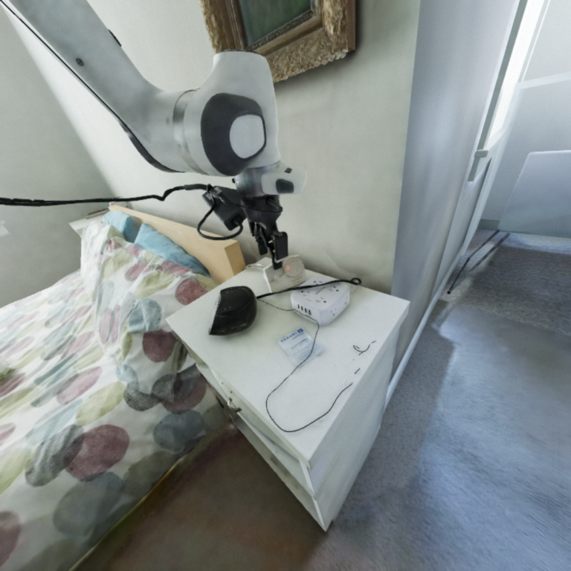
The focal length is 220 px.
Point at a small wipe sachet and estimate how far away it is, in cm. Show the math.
Location: (295, 344)
Endpoints: (286, 355), (310, 337)
Apparent size = sqrt((310 - 286)**2 + (355 - 337)**2) = 30 px
Actual size ~ 5.9 cm
Depth = focal length * actual size / apparent size = 220 * 5.9 / 30 = 43.3 cm
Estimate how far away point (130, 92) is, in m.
0.266
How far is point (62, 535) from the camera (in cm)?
54.2
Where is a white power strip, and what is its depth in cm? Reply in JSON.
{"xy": [317, 309], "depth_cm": 42.9}
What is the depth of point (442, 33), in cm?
34.1
